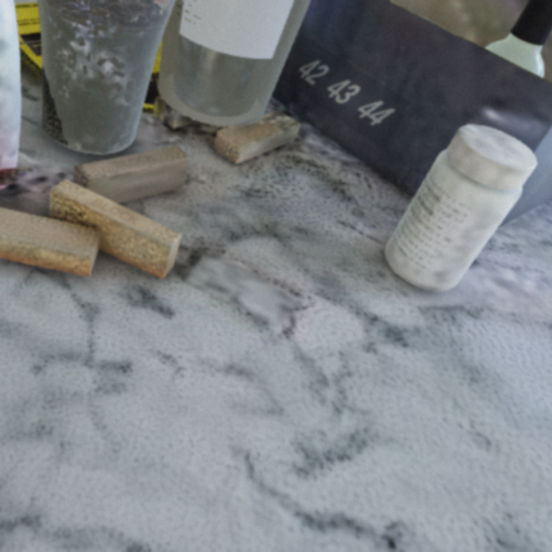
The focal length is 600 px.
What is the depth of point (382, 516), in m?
0.26
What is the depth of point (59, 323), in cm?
29.6
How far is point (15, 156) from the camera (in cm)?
34.2
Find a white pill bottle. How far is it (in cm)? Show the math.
Pixel: (440, 256)
Edges: (410, 203), (484, 245)
Size in pixels = √((484 − 410)² + (245 − 203)²) = 85 px
Physical size ≈ 4.9 cm
Depth = focal length × physical size ÷ size in pixels = 600 × 4.9 ÷ 85 = 34.6 cm
